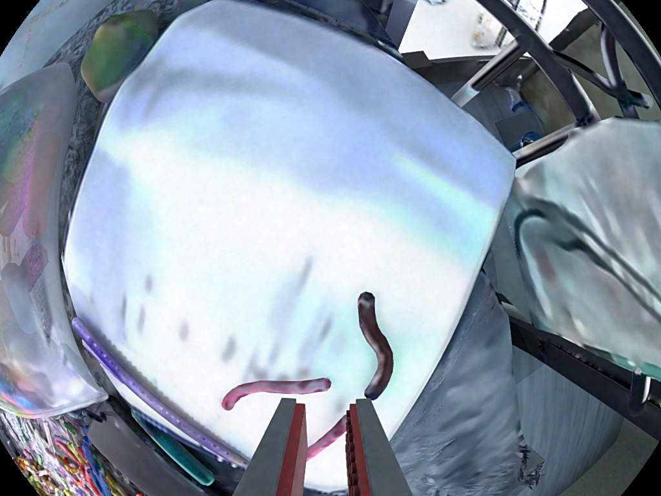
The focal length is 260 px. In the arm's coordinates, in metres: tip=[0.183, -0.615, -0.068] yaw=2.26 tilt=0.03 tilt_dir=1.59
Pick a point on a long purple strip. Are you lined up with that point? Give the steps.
Long purple strip: pixel (159, 408)
Where the gripper would land: (325, 384)
Gap right in the picture: about -0.084 m
Gap up in the picture: about -0.024 m
Picture right, in the arm's axes = (cos(yaw), sin(yaw)) = (cos(2.26), sin(2.26)) = (-0.636, 0.772)
Picture up, in the arm's axes = (-sin(yaw), cos(yaw)) = (-0.772, -0.636)
Move = gap right * picture right + gap up * picture up = -0.084 * (-0.636, 0.772) + (-0.024) * (-0.772, -0.636) = (0.072, -0.050) m
Target = tip + move = (0.183, -0.615) + (0.072, -0.050) = (0.255, -0.665) m
Distance to move = sqrt(0.072^2 + (-0.050)^2) = 0.088 m
Lined up (within 0.02 m)? 0.088 >= 0.02, so no
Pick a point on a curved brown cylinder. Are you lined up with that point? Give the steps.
Curved brown cylinder: pixel (374, 340)
Where the gripper would land: (325, 384)
Gap right in the picture: about 0.019 m
Gap up in the picture: about 0.020 m
Picture right, in the arm's axes = (cos(yaw), sin(yaw)) = (cos(2.26), sin(2.26)) = (-0.636, 0.772)
Picture up, in the arm's axes = (-sin(yaw), cos(yaw)) = (-0.772, -0.636)
Move = gap right * picture right + gap up * picture up = 0.019 * (-0.636, 0.772) + 0.020 * (-0.772, -0.636) = (-0.028, 0.002) m
Target = tip + move = (0.183, -0.615) + (-0.028, 0.002) = (0.155, -0.613) m
Distance to move = sqrt((-0.028)^2 + 0.002^2) = 0.028 m
Lined up (within 0.02 m)? 0.028 >= 0.02, so no
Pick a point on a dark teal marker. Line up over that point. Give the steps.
Dark teal marker: pixel (168, 444)
Where the gripper would land: (325, 384)
Gap right in the picture: about -0.093 m
Gap up in the picture: about -0.058 m
Picture right, in the arm's axes = (cos(yaw), sin(yaw)) = (cos(2.26), sin(2.26)) = (-0.636, 0.772)
Picture up, in the arm's axes = (-sin(yaw), cos(yaw)) = (-0.772, -0.636)
Move = gap right * picture right + gap up * picture up = -0.093 * (-0.636, 0.772) + (-0.058) * (-0.772, -0.636) = (0.104, -0.035) m
Target = tip + move = (0.183, -0.615) + (0.104, -0.035) = (0.287, -0.650) m
Distance to move = sqrt(0.104^2 + (-0.035)^2) = 0.110 m
Lined up to begin with (within 0.02 m)? 0.110 >= 0.02, so no
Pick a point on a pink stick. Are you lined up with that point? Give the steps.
Pink stick: pixel (335, 434)
Where the gripper would land: (325, 384)
Gap right in the picture: about 0.004 m
Gap up in the picture: about -0.031 m
Picture right, in the arm's axes = (cos(yaw), sin(yaw)) = (cos(2.26), sin(2.26)) = (-0.636, 0.772)
Picture up, in the arm's axes = (-sin(yaw), cos(yaw)) = (-0.772, -0.636)
Move = gap right * picture right + gap up * picture up = 0.004 * (-0.636, 0.772) + (-0.031) * (-0.772, -0.636) = (0.021, 0.023) m
Target = tip + move = (0.183, -0.615) + (0.021, 0.023) = (0.204, -0.592) m
Distance to move = sqrt(0.021^2 + 0.023^2) = 0.031 m
Lined up (within 0.02 m)? 0.031 >= 0.02, so no
